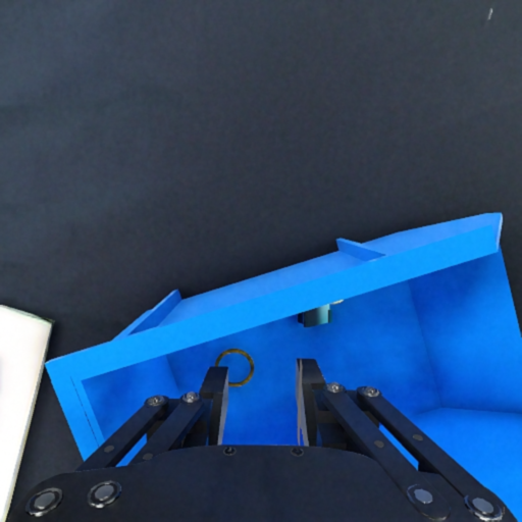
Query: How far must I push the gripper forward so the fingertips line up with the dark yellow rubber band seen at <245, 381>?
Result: In the pointing direction, the distance still to close between the jaws and the dark yellow rubber band seen at <245, 381> is 4.8 centimeters.
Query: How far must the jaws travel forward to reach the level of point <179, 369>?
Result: The approach-axis offset between the TCP and point <179, 369> is 5.0 centimeters.
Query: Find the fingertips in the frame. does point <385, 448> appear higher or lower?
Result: Point <385, 448> is lower in the frame.
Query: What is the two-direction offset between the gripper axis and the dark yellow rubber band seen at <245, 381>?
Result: The sideways and vertical offset from the gripper's axis to the dark yellow rubber band seen at <245, 381> is 0.9 centimeters to the left and 2.4 centimeters down.
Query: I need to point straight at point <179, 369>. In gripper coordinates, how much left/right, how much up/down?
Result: The in-plane displacement from the gripper axis to point <179, 369> amounts to 4.3 centimeters to the left and 1.8 centimeters down.
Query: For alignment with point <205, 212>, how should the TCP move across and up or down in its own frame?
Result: In the wrist camera view, aligning the jaws with point <205, 212> takes a move of 2.9 centimeters to the left and 6.4 centimeters up.
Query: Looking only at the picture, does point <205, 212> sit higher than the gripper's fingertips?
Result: Yes.
